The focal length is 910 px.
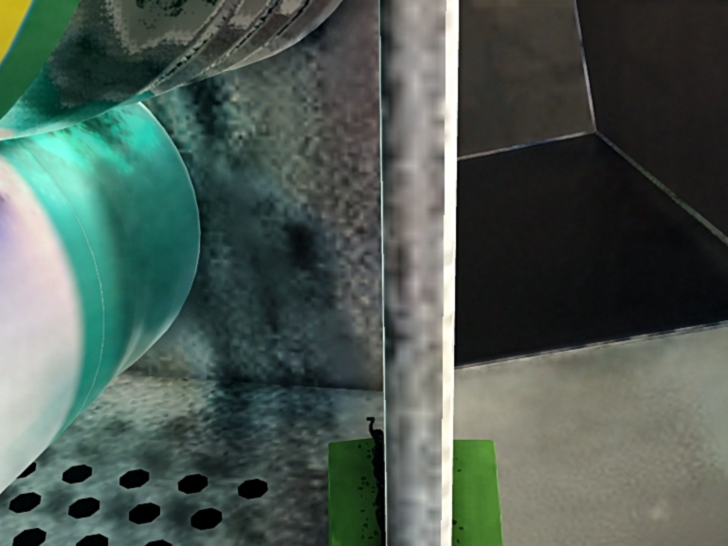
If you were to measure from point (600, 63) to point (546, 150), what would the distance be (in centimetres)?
6.5

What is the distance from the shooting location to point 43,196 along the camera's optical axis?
0.151 m

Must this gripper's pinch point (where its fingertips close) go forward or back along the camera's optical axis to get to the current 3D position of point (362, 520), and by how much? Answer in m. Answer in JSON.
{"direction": "back", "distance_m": 0.018}

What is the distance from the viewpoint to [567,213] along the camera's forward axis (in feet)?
1.287

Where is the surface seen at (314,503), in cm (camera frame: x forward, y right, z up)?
(18.5, -1.0, -4.7)

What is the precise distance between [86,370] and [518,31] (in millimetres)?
455

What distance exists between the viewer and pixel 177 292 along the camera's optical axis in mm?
200

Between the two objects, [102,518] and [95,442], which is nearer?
[102,518]

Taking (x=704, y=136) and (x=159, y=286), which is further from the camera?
(x=704, y=136)

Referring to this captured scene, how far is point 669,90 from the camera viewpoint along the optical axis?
0.350m

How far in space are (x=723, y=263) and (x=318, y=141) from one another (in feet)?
0.499

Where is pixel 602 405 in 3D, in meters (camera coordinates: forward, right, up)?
(0.252, 0.066, -0.037)

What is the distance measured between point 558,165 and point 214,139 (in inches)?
12.63

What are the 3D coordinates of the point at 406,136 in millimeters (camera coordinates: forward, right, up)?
(87, 4, 13)

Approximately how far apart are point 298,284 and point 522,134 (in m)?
0.387

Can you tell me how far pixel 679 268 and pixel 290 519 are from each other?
16.9 cm

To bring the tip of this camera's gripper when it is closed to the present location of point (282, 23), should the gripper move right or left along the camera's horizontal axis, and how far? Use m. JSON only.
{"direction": "left", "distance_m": 0.020}

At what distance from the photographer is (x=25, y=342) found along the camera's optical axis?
0.137m

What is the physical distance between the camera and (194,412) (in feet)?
0.710

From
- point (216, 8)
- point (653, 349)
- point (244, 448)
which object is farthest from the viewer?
point (653, 349)

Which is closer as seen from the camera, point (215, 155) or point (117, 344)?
point (117, 344)

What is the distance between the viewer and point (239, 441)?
20.5 cm

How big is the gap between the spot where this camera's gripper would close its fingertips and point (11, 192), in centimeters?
7.7

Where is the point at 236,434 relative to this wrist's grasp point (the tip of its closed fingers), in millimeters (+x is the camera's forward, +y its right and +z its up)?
(74, -36, -5)

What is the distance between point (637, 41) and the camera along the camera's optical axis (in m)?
0.393

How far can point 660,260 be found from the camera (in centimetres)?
30.5

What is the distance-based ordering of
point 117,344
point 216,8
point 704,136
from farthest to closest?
point 704,136, point 117,344, point 216,8
